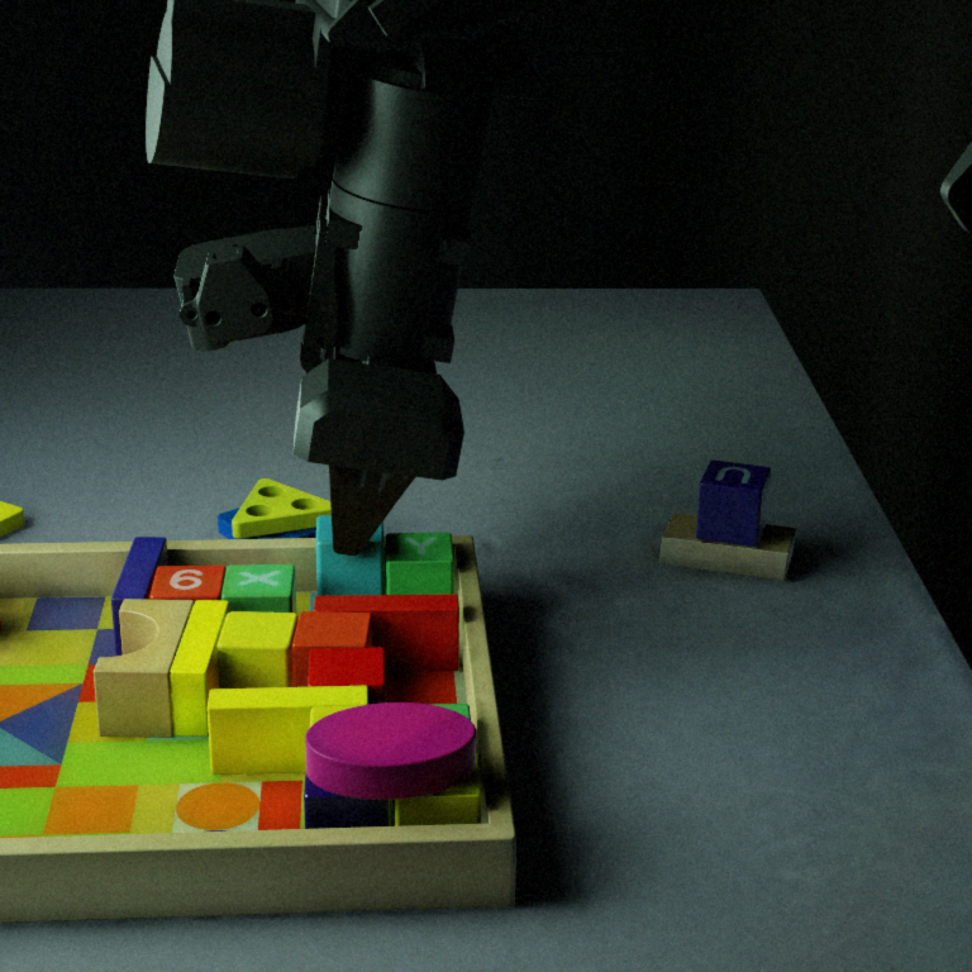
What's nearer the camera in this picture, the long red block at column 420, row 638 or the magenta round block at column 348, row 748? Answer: the magenta round block
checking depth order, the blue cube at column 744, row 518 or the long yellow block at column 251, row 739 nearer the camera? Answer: the long yellow block
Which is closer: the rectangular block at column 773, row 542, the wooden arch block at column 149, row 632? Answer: the wooden arch block
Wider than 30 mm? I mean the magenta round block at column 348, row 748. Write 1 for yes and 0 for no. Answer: 1
